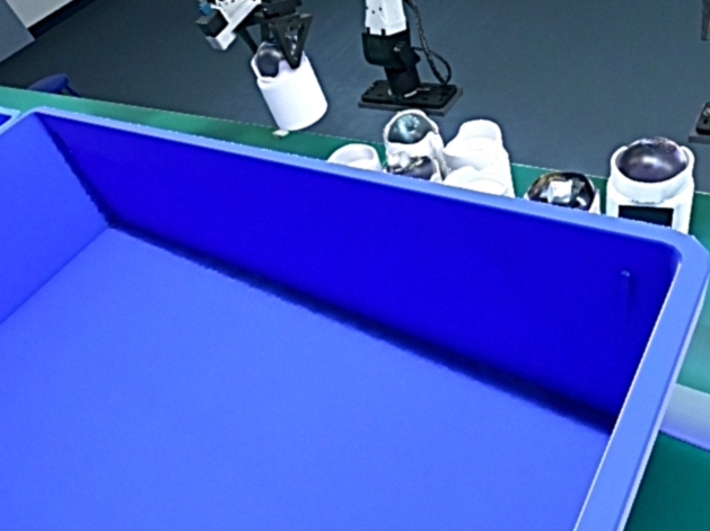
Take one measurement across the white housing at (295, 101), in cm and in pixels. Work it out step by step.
Actual span ≈ 11.5 cm
Endpoints: (278, 62), (306, 126)
Apparent span = sqrt((306 - 278)^2 + (126 - 62)^2) = 70 px
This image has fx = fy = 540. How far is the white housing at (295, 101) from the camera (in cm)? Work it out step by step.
Distance from the camera = focal length * actual span / apparent span = 540 * 11.5 / 70 = 88.7 cm
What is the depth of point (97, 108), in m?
1.65
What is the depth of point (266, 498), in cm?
34.4
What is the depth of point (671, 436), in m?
0.30
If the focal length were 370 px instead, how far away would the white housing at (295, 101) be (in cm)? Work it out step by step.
Distance from the camera = focal length * actual span / apparent span = 370 * 11.5 / 70 = 60.8 cm
